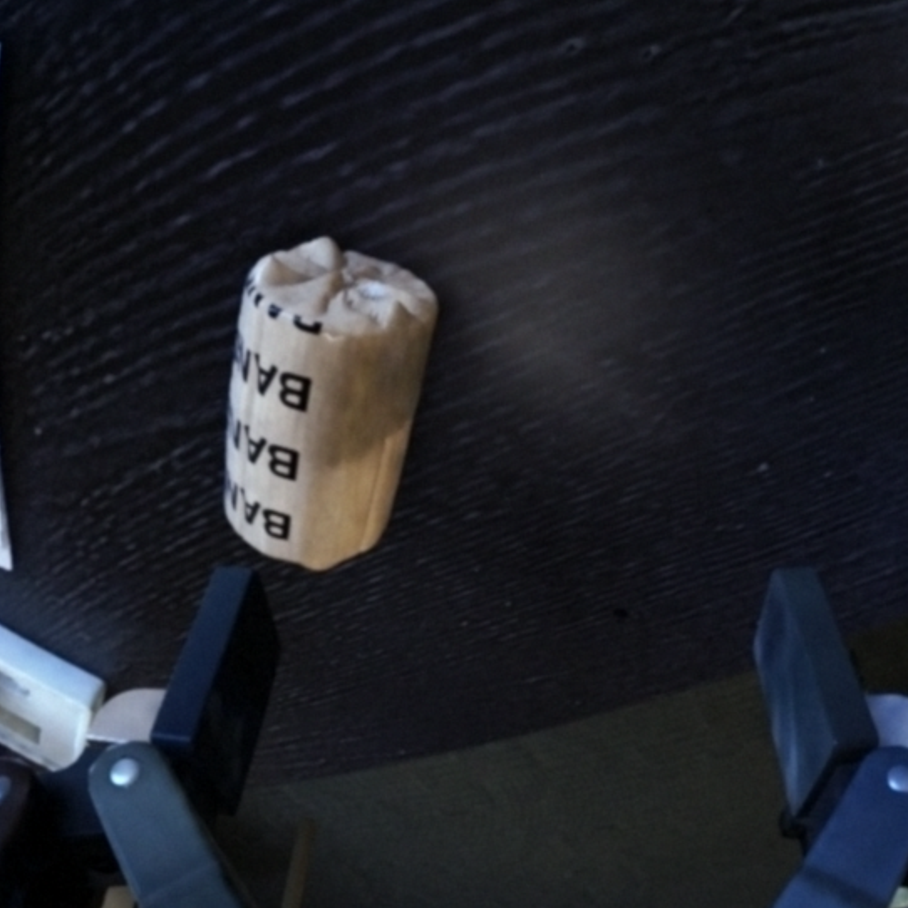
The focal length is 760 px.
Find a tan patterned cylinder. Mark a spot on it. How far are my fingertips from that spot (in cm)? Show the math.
Where the fingertips would meet: at (517, 563), depth ≈ 13.7 cm
Tan patterned cylinder: at (285, 478), depth ≈ 18.5 cm
Forward = object depth − fingertip depth = 18.5 − 13.7 = 4.8 cm
Right of the fingertips ≈ -5.9 cm
Down from the fingertips ≈ -1.4 cm
Straight-line distance = √(forward² + right² + down²) = √(4.8² + (-5.9)² + (-1.4)²) = 7.7 cm
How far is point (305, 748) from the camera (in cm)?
33.7
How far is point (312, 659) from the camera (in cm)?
29.8
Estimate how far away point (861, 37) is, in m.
0.16
